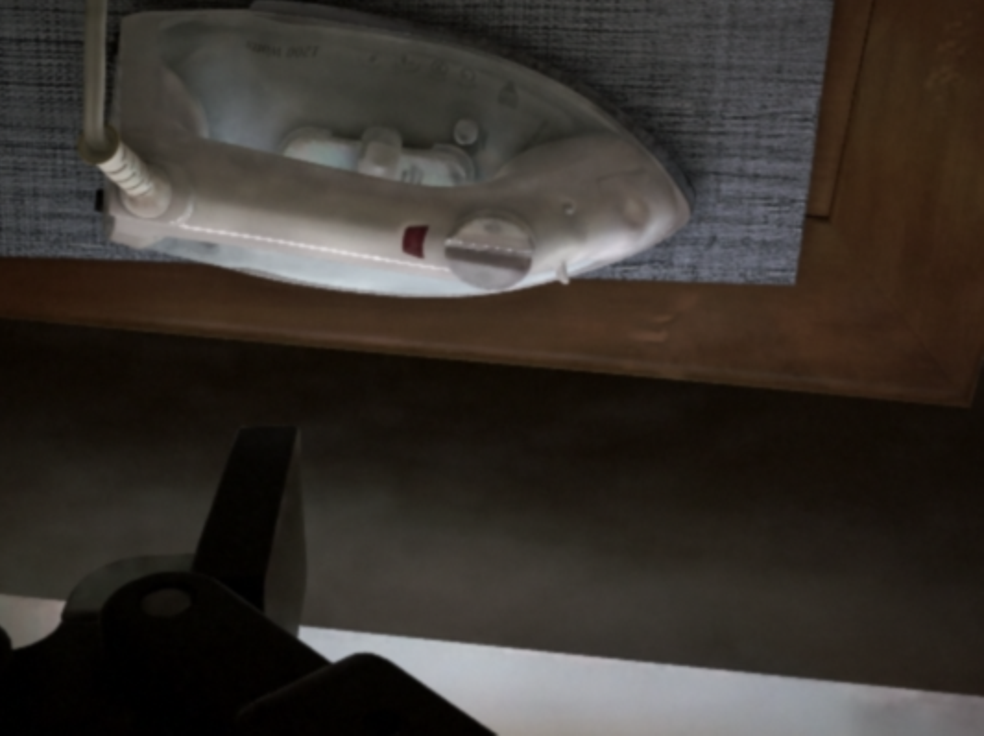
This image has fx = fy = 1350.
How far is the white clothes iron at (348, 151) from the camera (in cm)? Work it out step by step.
True size ≈ 24.0 cm
Edge pixels: (110, 107), (691, 215)
Apparent size = √((691 − 110)² + (215 − 107)²) = 591 px
Depth = focal length × true size ÷ apparent size = 1350 × 24.0 ÷ 591 = 54.8 cm
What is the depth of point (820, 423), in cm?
80.7
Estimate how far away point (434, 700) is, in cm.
9.5
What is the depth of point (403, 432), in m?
0.737
